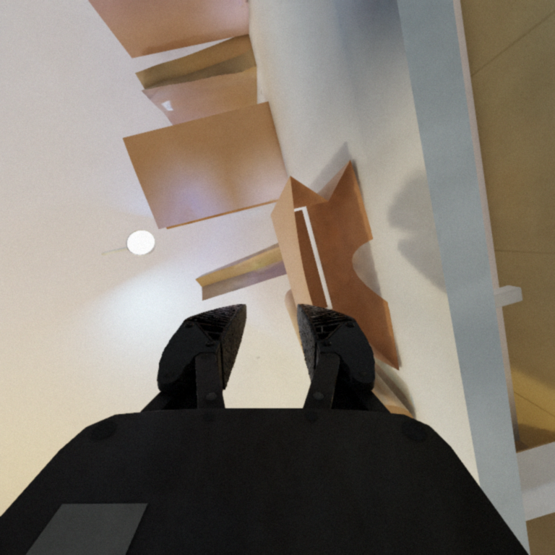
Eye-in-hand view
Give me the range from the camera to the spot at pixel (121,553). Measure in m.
0.036
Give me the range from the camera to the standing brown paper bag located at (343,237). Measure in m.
0.324
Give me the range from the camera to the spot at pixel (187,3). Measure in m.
0.462
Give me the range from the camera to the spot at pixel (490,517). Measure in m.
0.040
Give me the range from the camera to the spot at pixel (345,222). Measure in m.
0.298
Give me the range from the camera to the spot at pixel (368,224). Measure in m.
0.241
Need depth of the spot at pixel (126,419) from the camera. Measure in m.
0.059
